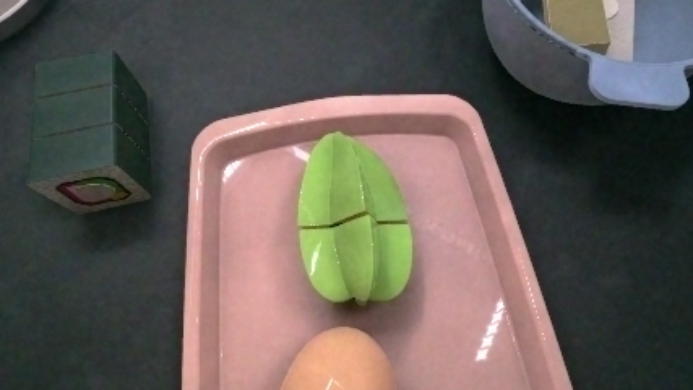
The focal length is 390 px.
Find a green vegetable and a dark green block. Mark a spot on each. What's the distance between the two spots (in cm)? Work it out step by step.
Green vegetable: at (341, 199), depth ≈ 15.4 cm
Dark green block: at (98, 164), depth ≈ 16.3 cm
Difference across the image ≈ 10.3 cm
Depth difference = 16.3 − 15.4 = 0.9 cm
Total distance = √(difference across the image² + depth difference²) = √(10.3² + 0.9²) = 10.3 cm
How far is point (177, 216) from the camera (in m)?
0.193
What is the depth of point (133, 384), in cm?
16.3
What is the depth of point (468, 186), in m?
0.196
